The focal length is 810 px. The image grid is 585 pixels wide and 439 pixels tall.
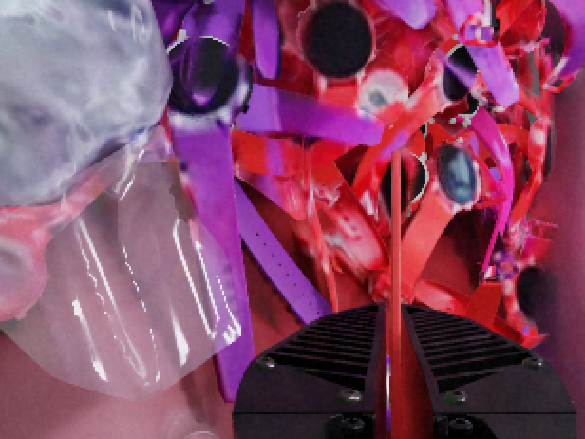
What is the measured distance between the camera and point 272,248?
1.208ft

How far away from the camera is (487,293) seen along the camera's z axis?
389 millimetres

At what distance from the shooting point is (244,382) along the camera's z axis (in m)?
0.139

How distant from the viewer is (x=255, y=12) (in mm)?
316

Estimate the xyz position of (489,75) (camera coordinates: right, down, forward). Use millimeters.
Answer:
(98, -72, 394)

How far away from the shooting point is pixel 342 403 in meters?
0.128

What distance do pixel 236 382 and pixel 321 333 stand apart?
5.99 inches

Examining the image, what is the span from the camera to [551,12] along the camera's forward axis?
1.668ft

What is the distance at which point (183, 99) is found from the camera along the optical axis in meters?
0.297

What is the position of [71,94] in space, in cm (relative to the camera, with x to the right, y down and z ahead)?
(-6.6, -3.8, 25.4)

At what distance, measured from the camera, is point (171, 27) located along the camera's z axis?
0.294m

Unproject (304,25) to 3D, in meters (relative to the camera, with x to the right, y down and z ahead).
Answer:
(0.006, -0.083, 0.348)

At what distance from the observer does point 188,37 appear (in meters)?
0.306
